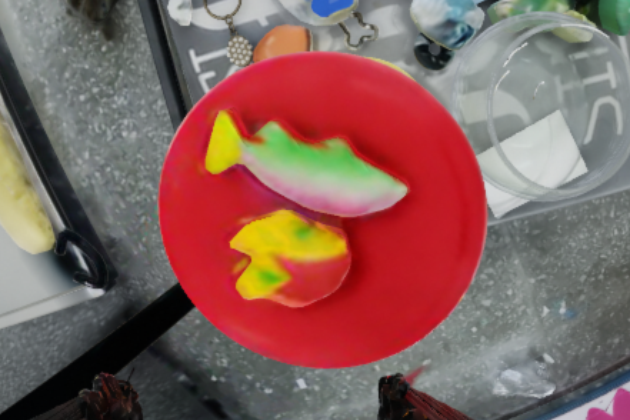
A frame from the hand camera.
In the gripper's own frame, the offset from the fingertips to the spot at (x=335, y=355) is 0.021 m right, 0.023 m down and 0.052 m forward.
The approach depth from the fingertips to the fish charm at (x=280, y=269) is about 0.048 m.
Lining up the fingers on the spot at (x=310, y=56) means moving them 0.012 m right and 0.057 m up.
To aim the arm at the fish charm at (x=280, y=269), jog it 0.005 m right and 0.006 m up.
